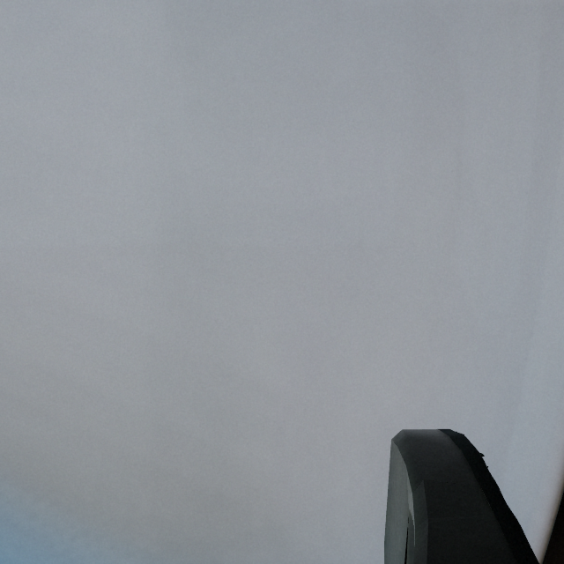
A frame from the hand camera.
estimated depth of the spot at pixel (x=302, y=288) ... 20.7 cm
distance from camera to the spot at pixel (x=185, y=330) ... 22.9 cm
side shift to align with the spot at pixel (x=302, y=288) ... Left by 1.3 cm
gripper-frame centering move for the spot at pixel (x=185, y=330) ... Left by 3.5 cm and down by 3.4 cm
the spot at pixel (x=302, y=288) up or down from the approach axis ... Down
